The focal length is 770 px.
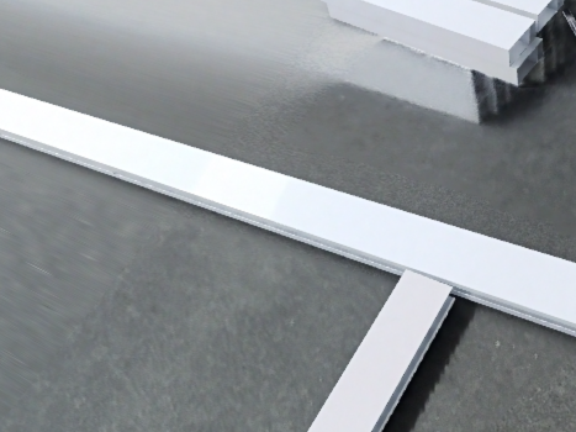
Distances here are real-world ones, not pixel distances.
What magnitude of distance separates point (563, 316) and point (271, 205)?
1.534 ft

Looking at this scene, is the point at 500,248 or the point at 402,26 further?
the point at 402,26

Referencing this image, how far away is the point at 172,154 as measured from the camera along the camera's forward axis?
1321 millimetres

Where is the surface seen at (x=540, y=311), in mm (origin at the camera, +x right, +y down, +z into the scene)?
(322, 122, 957)

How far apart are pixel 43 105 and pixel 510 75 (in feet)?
2.86

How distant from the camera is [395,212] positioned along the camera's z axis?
1116 mm

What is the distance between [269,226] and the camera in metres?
1.20

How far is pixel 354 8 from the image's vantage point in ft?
4.62

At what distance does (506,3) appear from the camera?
4.154 ft

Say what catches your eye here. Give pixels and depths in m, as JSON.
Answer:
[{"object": "long white bar", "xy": [507, 272], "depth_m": 1.005}]

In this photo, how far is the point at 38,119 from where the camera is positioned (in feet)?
4.85

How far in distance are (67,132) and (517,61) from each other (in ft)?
2.66

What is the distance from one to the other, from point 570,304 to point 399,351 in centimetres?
22.7

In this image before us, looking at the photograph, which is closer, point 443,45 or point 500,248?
point 500,248

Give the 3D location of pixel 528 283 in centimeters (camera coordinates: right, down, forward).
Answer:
(31.6, 8.8, 98.6)

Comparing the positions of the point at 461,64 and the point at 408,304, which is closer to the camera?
the point at 408,304

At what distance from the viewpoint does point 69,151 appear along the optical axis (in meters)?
1.40

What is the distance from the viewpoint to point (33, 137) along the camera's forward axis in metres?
1.45
